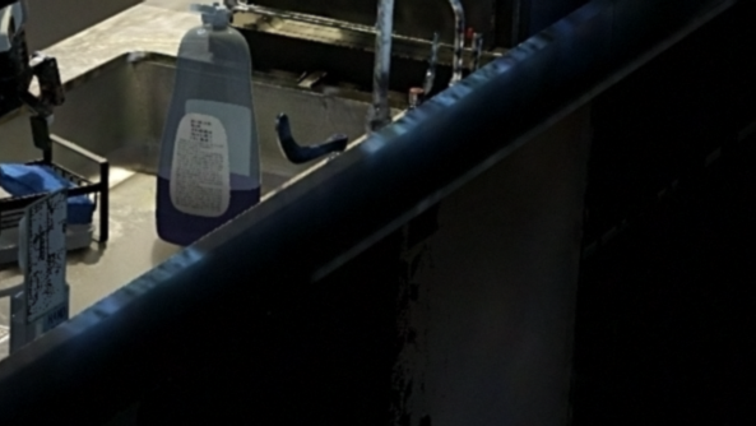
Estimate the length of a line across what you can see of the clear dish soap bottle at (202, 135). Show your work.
Actual span ≈ 10.3 cm
Edges: (161, 135), (258, 135)
Span in pixels = 258 − 161 = 97 px
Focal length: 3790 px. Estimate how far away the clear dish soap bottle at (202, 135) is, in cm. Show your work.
Depth = focal length × actual span ÷ span in pixels = 3790 × 10.3 ÷ 97 = 402.4 cm
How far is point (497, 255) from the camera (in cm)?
448.1
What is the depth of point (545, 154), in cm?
455.7
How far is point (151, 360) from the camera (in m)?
3.67
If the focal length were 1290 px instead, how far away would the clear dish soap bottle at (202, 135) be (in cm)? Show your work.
Depth = focal length × actual span ÷ span in pixels = 1290 × 10.3 ÷ 97 = 137.0 cm
